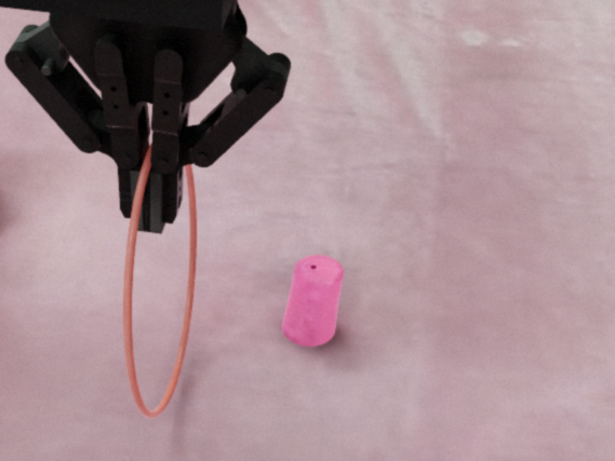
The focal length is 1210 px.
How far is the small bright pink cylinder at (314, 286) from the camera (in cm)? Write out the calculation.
Actual size ~ 5.3 cm
Opposite edges: (305, 346), (320, 254)
Size in pixels = sqrt((320 - 305)**2 + (346 - 254)**2) = 93 px
Depth = focal length * actual size / size in pixels = 1210 * 5.3 / 93 = 69.0 cm
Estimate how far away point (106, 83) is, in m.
0.522
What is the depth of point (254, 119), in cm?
52.8
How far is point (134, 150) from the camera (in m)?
0.547
